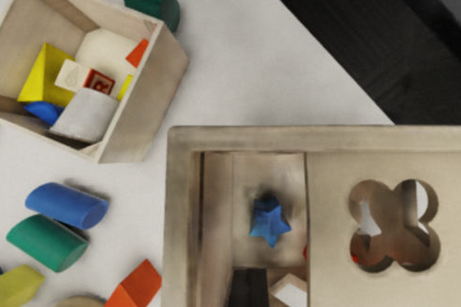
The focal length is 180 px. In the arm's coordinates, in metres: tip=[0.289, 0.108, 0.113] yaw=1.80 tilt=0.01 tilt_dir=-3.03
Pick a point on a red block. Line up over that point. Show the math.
Red block: at (144, 290)
Spot straight below the gripper: (253, 202)
Gap right in the image ≈ -0.105 m
Gap up in the image ≈ -0.078 m
Image right, in the arm's axes = (cos(yaw), sin(yaw)) = (cos(1.80), sin(1.80)) = (-0.227, 0.974)
Image up, in the arm's axes = (-sin(yaw), cos(yaw)) = (-0.974, -0.227)
Move = gap right × image right + gap up × image up = -0.105 × (-0.227, 0.974) + (-0.078) × (-0.974, -0.227) = (0.100, -0.085) m
Goal = tip + move = (0.289, 0.108) + (0.100, -0.085) = (0.389, 0.023) m
Distance to move = √(0.100² + (-0.085)²) = 0.131 m
Lined up to begin with (within 0.02 m)? 0.131 ≥ 0.02, so no
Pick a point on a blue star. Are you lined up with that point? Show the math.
Blue star: at (268, 220)
Spot straight below the gripper: (253, 202)
Gap right in the image ≈ 0.013 m
Gap up in the image ≈ -0.006 m
Image right, in the arm's axes = (cos(yaw), sin(yaw)) = (cos(1.80), sin(1.80)) = (-0.227, 0.974)
Image up, in the arm's axes = (-sin(yaw), cos(yaw)) = (-0.974, -0.227)
Move = gap right × image right + gap up × image up = 0.013 × (-0.227, 0.974) + (-0.006) × (-0.974, -0.227) = (0.003, 0.014) m
Goal = tip + move = (0.289, 0.108) + (0.003, 0.014) = (0.292, 0.122) m
Distance to move = √(0.003² + 0.014²) = 0.014 m
Lined up (within 0.02 m)? 0.014 < 0.02, so yes
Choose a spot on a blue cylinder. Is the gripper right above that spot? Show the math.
Blue cylinder: at (69, 203)
Spot straight below the gripper: (253, 202)
Gap right in the image ≈ -0.182 m
Gap up in the image ≈ 0.006 m
Image right, in the arm's axes = (cos(yaw), sin(yaw)) = (cos(1.80), sin(1.80)) = (-0.227, 0.974)
Image up, in the arm's axes = (-sin(yaw), cos(yaw)) = (-0.974, -0.227)
Move = gap right × image right + gap up × image up = -0.182 × (-0.227, 0.974) + 0.006 × (-0.974, -0.227) = (0.035, -0.179) m
Goal = tip + move = (0.289, 0.108) + (0.035, -0.179) = (0.324, -0.071) m
Distance to move = √(0.035² + (-0.179)²) = 0.182 m
Lined up (within 0.02 m)? 0.182 ≥ 0.02, so no
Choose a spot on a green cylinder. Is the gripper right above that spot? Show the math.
Green cylinder: at (37, 238)
Spot straight below the gripper: (253, 202)
Gap right in the image ≈ -0.212 m
Gap up in the image ≈ -0.029 m
Image right, in the arm's axes = (cos(yaw), sin(yaw)) = (cos(1.80), sin(1.80)) = (-0.227, 0.974)
Image up, in the arm's axes = (-sin(yaw), cos(yaw)) = (-0.974, -0.227)
Move = gap right × image right + gap up × image up = -0.212 × (-0.227, 0.974) + (-0.029) × (-0.974, -0.227) = (0.076, -0.200) m
Goal = tip + move = (0.289, 0.108) + (0.076, -0.200) = (0.365, -0.092) m
Distance to move = √(0.076² + (-0.200)²) = 0.214 m
Lined up (within 0.02 m)? 0.214 ≥ 0.02, so no
